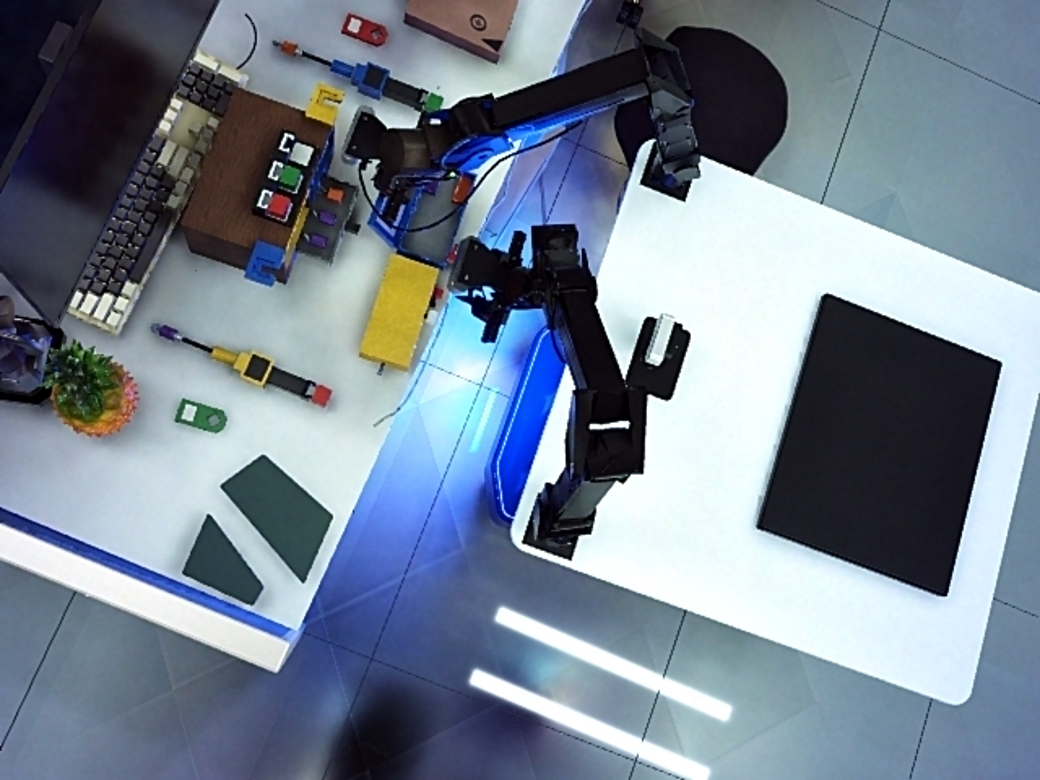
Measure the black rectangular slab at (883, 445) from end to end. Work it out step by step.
Physical span ≈ 39.9 cm
Endpoints: (850, 563), (917, 328)
Span in the image = √((917 − 850)² + (563 − 328)²) = 244 px
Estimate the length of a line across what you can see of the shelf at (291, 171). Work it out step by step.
Physical span ≈ 30.6 cm
Endpoints: (249, 279), (326, 85)
Span in the image = √((326 − 249)² + (279 − 85)²) = 209 px
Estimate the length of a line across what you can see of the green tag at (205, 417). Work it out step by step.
Physical span ≈ 7.0 cm
Endpoints: (177, 409), (225, 423)
Span in the image = √((225 − 177)² + (423 − 409)²) = 50 px
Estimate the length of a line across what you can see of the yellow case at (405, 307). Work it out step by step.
Physical span ≈ 16.3 cm
Endpoints: (387, 365), (420, 263)
Span in the image = √((420 − 387)² + (365 − 263)²) = 107 px
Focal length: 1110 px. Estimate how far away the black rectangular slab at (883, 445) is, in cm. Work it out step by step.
Depth = focal length × physical span ÷ span in the image = 1110 × 39.9 ÷ 244 = 181.5 cm
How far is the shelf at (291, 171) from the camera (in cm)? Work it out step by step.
Depth = focal length × physical span ÷ span in the image = 1110 × 30.6 ÷ 209 = 162.5 cm
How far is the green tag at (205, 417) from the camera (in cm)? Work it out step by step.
Depth = focal length × physical span ÷ span in the image = 1110 × 7.0 ÷ 50 = 155.4 cm
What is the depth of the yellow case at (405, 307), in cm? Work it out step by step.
Depth = focal length × physical span ÷ span in the image = 1110 × 16.3 ÷ 107 = 169.1 cm
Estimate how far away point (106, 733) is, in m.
2.17
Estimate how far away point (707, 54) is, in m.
2.48
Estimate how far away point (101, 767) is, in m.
2.16
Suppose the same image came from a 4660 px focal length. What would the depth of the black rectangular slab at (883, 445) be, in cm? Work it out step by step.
Depth = focal length × physical span ÷ span in the image = 4660 × 39.9 ÷ 244 = 762.0 cm
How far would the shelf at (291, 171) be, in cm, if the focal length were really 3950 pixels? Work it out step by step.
Depth = focal length × physical span ÷ span in the image = 3950 × 30.6 ÷ 209 = 578.3 cm
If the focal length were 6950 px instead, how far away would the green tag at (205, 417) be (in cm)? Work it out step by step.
Depth = focal length × physical span ÷ span in the image = 6950 × 7.0 ÷ 50 = 973.0 cm
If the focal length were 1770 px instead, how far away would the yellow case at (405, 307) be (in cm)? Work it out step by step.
Depth = focal length × physical span ÷ span in the image = 1770 × 16.3 ÷ 107 = 269.6 cm
